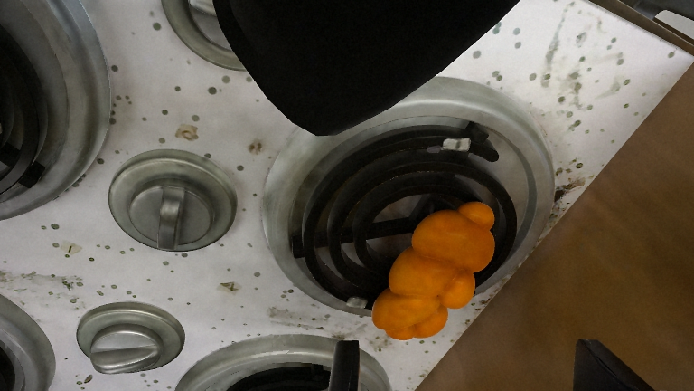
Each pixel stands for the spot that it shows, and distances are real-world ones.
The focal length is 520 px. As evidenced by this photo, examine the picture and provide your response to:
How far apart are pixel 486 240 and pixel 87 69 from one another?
16.4cm

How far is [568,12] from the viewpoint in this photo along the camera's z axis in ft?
0.653

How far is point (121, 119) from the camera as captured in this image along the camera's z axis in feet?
0.672

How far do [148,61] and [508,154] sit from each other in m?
0.150

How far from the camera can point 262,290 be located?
0.271 m

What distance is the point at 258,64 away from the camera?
0.032m

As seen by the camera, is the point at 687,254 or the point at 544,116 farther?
the point at 544,116

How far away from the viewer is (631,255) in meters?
0.220

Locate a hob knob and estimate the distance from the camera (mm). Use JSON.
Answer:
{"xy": [174, 200], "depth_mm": 210}

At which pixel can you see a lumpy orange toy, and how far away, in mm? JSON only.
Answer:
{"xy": [446, 278], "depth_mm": 221}

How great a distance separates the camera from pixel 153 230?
225mm

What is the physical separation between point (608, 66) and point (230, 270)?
0.193 m

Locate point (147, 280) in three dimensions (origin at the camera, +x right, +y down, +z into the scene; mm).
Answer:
(-98, 41, 257)

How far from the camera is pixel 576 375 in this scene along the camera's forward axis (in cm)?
15.4

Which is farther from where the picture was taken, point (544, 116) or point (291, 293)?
point (291, 293)

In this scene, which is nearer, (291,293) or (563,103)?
(563,103)

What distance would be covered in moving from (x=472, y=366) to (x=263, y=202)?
155 mm

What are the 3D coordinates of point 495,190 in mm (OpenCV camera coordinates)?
(63, -2, 223)

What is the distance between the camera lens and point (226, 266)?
25.8 centimetres
